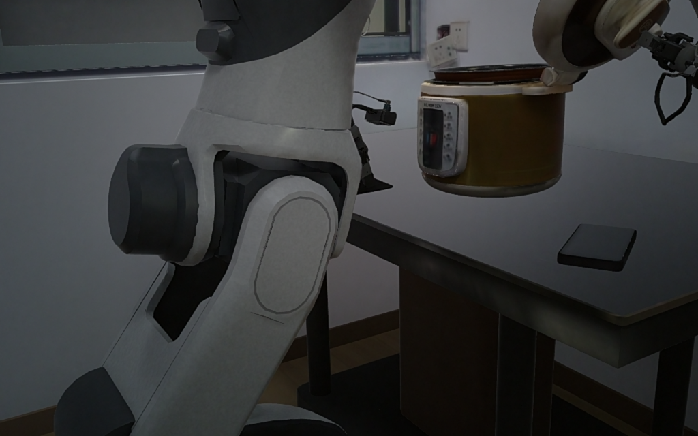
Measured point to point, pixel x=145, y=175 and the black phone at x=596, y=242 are 23.9 inches apart.
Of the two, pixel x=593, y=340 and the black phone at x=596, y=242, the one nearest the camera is pixel x=593, y=340.
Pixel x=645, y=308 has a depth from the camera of 27.8 inches.
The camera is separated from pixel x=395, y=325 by 93.8 inches.
